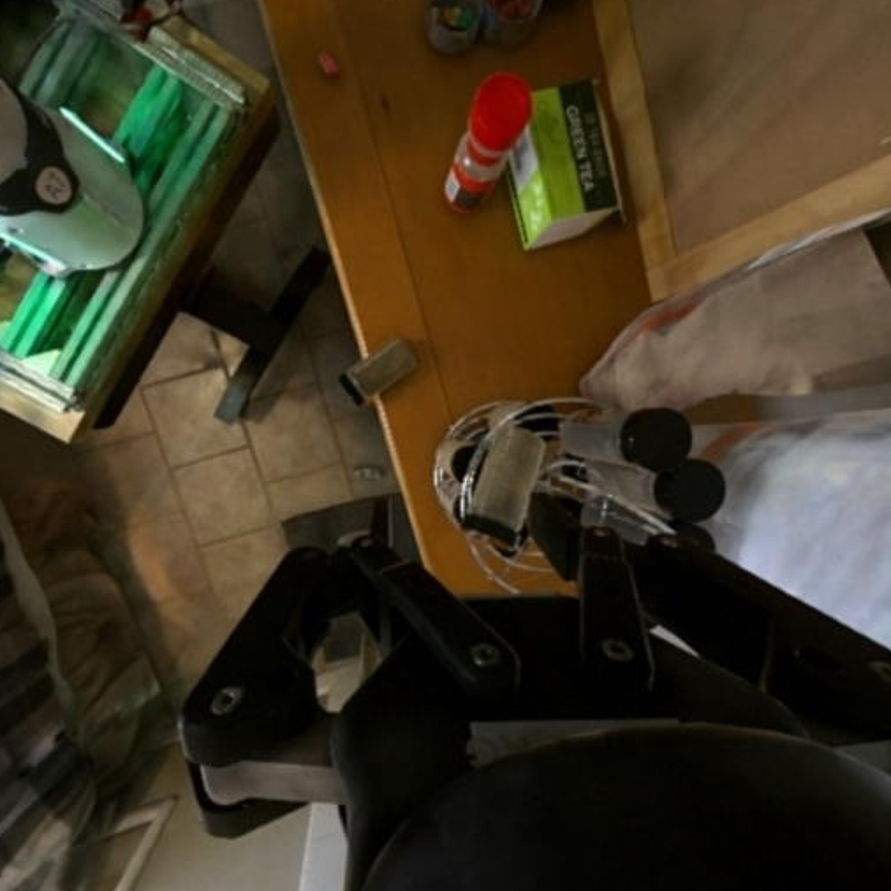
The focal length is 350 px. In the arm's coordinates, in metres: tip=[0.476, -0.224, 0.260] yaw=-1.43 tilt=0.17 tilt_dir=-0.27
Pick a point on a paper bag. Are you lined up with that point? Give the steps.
Paper bag: at (865, 335)
Where the gripper would land: (402, 444)
Error right in the picture ≈ 0.243 m
Error up in the picture ≈ 0.082 m
Picture right, in the arm's axes = (cos(yaw), sin(yaw)) = (cos(-1.43), sin(-1.43)) = (0.140, -0.990)
Picture up, in the arm's axes = (-sin(yaw), cos(yaw)) = (0.990, 0.140)
Move = error right × picture right + error up × picture up = 0.243 × (0.140, -0.990) + 0.082 × (0.990, 0.140) = (0.115, -0.229) m
New position = tip + move = (0.476, -0.224) + (0.115, -0.229) = (0.591, -0.453) m
Distance to move = √(0.115² + (-0.229)²) = 0.256 m
Lined up (within 0.02 m)? 0.256 ≥ 0.02, so no
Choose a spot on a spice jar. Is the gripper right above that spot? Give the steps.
Spice jar: at (499, 472)
Where the gripper would land: (402, 444)
Error right in the picture ≈ 0.058 m
Error up in the picture ≈ -0.004 m
Picture right, in the arm's axes = (cos(yaw), sin(yaw)) = (cos(-1.43), sin(-1.43)) = (0.140, -0.990)
Picture up, in the arm's axes = (-sin(yaw), cos(yaw)) = (0.990, 0.140)
Move = error right × picture right + error up × picture up = 0.058 × (0.140, -0.990) + (-0.004) × (0.990, 0.140) = (0.004, -0.058) m
New position = tip + move = (0.476, -0.224) + (0.004, -0.058) = (0.480, -0.282) m
Distance to move = √(0.004² + (-0.058)²) = 0.058 m
Lined up (within 0.02 m)? 0.058 ≥ 0.02, so no
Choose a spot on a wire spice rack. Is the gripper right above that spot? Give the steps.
Wire spice rack: at (478, 435)
Where the gripper would land: (402, 444)
Error right in the picture ≈ 0.098 m
Error up in the picture ≈ 0.008 m
Picture right, in the arm's axes = (cos(yaw), sin(yaw)) = (cos(-1.43), sin(-1.43)) = (0.140, -0.990)
Picture up, in the arm's axes = (-sin(yaw), cos(yaw)) = (0.990, 0.140)
Move = error right × picture right + error up × picture up = 0.098 × (0.140, -0.990) + 0.008 × (0.990, 0.140) = (0.022, -0.096) m
New position = tip + move = (0.476, -0.224) + (0.022, -0.096) = (0.498, -0.320) m
Distance to move = √(0.022² + (-0.096)²) = 0.098 m
Lined up (within 0.02 m)? 0.098 ≥ 0.02, so no
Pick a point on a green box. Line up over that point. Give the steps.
Green box: at (564, 175)
Where the gripper would land: (402, 444)
Error right in the picture ≈ 0.178 m
Error up in the picture ≈ 0.292 m
Picture right, in the arm's axes = (cos(yaw), sin(yaw)) = (cos(-1.43), sin(-1.43)) = (0.140, -0.990)
Picture up, in the arm's axes = (-sin(yaw), cos(yaw)) = (0.990, 0.140)
Move = error right × picture right + error up × picture up = 0.178 × (0.140, -0.990) + 0.292 × (0.990, 0.140) = (0.314, -0.135) m
New position = tip + move = (0.476, -0.224) + (0.314, -0.135) = (0.790, -0.359) m
Distance to move = √(0.314² + (-0.135)²) = 0.342 m
Lined up before moving (within 0.02 m)? 0.342 ≥ 0.02, so no
